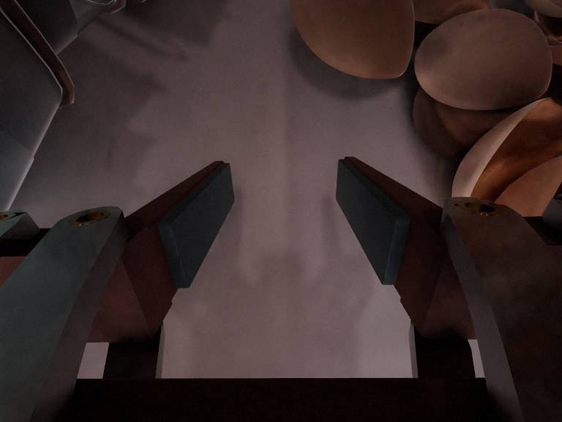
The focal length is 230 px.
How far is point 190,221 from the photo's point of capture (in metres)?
0.060

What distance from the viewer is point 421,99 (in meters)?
0.191

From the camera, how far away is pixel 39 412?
0.015 meters

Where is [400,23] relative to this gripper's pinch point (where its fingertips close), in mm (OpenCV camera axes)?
(78, -110, 41)

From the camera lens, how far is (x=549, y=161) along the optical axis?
159 mm

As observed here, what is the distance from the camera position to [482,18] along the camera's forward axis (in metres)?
0.174

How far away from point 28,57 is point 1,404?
0.323ft

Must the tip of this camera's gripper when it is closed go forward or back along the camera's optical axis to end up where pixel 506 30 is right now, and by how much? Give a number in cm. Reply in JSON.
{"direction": "forward", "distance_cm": 5.7}

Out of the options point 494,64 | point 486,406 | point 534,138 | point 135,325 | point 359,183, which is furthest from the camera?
point 534,138

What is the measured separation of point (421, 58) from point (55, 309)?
25.3 centimetres

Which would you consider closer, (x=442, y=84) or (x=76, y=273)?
(x=76, y=273)

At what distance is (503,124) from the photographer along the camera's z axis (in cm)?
15.4

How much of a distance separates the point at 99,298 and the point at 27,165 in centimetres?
9.1

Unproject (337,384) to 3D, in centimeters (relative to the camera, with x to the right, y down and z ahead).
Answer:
(0.5, 1.5, 1.9)

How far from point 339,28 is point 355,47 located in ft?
0.048

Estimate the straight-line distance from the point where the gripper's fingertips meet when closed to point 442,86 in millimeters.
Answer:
166

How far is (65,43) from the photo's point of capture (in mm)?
96

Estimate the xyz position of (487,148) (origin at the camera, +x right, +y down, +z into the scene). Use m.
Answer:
(0.137, -0.041, 0.149)

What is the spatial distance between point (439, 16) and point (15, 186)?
0.305 meters

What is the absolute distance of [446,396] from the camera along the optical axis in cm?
1.8

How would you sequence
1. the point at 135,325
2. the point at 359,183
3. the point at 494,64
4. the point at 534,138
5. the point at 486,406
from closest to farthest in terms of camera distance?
the point at 486,406
the point at 135,325
the point at 359,183
the point at 494,64
the point at 534,138

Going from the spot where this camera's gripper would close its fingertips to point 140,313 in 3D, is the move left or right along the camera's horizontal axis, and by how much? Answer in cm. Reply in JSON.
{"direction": "left", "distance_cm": 2.9}

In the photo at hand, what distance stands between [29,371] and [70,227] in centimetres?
2.8

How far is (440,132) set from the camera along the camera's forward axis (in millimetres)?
190

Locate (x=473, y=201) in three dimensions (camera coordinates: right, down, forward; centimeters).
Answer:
(3.4, -0.2, 4.0)

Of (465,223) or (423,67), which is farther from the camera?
(423,67)

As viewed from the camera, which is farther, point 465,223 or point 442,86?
point 442,86
